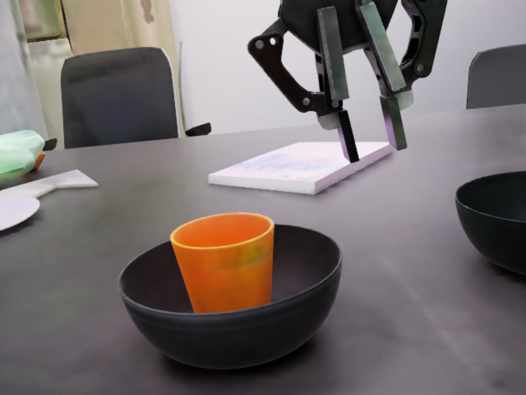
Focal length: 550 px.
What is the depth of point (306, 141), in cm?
122.6
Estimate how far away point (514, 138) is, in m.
1.021
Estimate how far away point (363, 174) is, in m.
0.893
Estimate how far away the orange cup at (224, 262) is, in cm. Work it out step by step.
Physical size ~ 6.9 cm
Edges: (180, 269), (272, 255)
Size in the image = sqrt((272 - 180)**2 + (269 - 255)**2) = 93 px
Distance from the camera = focal length * physical size / size in the image = 550 * 6.9 / 93 = 40.8 cm
